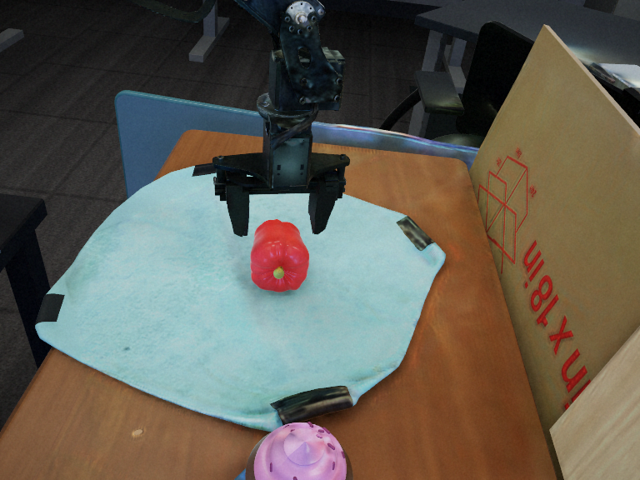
<question>Range to pixel (8, 387) in millimetres? Answer in a sentence.</question>
<answer>From where the picture was taken, pixel (8, 387) is about 1163 millimeters away.</answer>
<question>Please give distance of pixel (8, 387) from the red bell pepper at (270, 267). (in millimetres) Answer in a sentence.</question>
<answer>The direct distance between pixel (8, 387) and the red bell pepper at (270, 267) works out to 994 millimeters.</answer>
<question>What's the depth of pixel (388, 379) in this frame in millimetres? Answer in a sentence.</question>
<answer>Along the camera's viewing axis, pixel (388, 379) is 398 millimeters out.</answer>
<question>Pixel (388, 379) to pixel (533, 109), how far in millimetres? Answer in a sentence.</question>
<answer>Going straight from pixel (388, 379) to pixel (533, 109) covers 308 millimeters.</answer>
<question>Pixel (591, 373) nearer to the lens than pixel (265, 271)? (yes/no)</question>
<answer>Yes</answer>
<question>How far from the camera would you say the red bell pepper at (270, 267) is in millimetres? Answer in a sentence.</question>
<answer>Judging by eye, the red bell pepper at (270, 267) is 435 millimeters from the camera.</answer>
